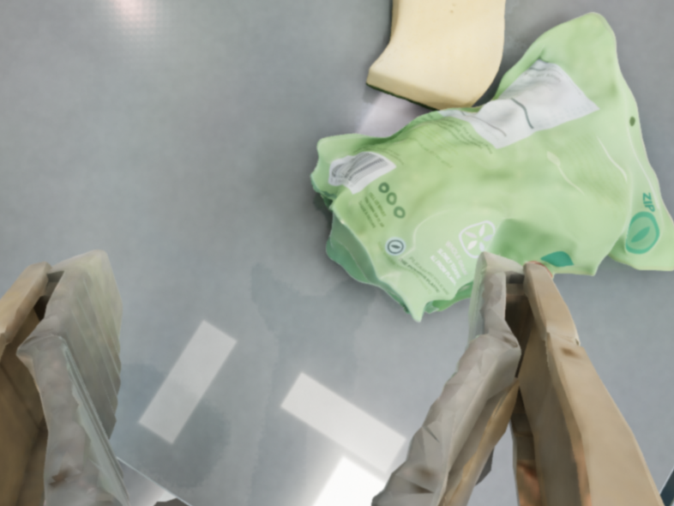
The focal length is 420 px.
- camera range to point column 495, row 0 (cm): 25.9
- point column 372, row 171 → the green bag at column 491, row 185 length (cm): 6.2
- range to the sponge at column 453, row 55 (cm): 25.7
